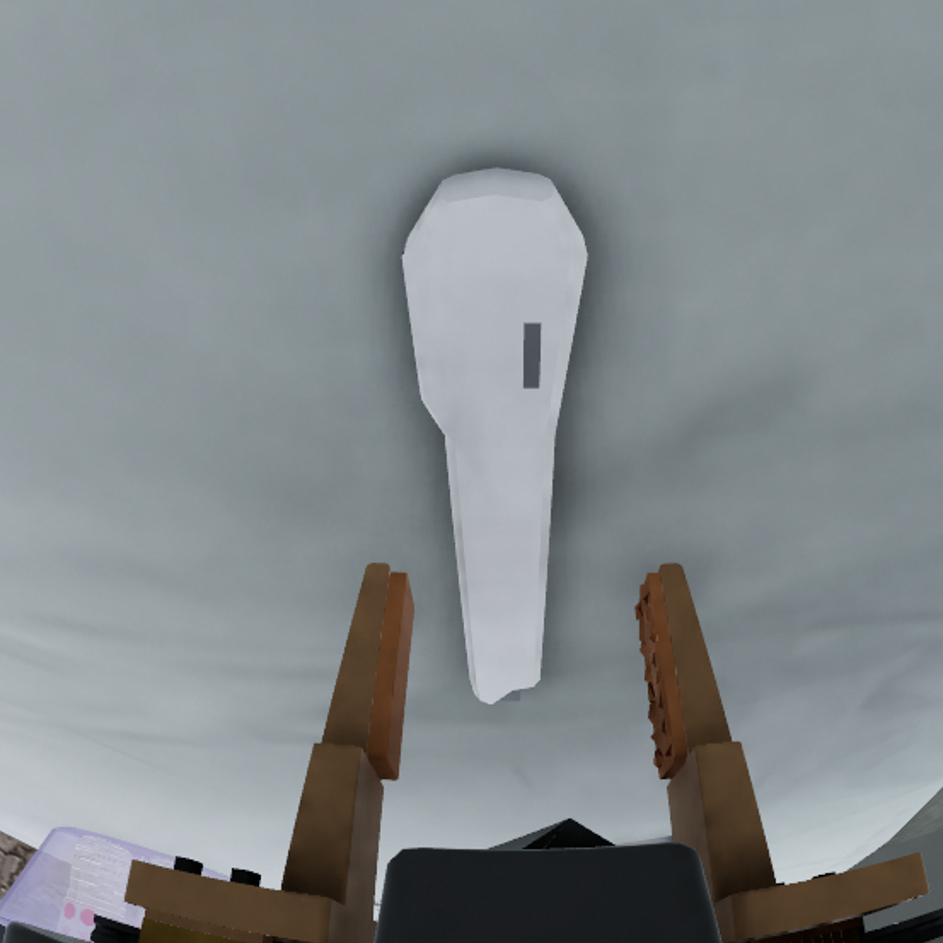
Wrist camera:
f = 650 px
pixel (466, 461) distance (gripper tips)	1 inch
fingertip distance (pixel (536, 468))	1 inch
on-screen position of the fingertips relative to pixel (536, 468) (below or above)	below
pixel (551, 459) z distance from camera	4 inches
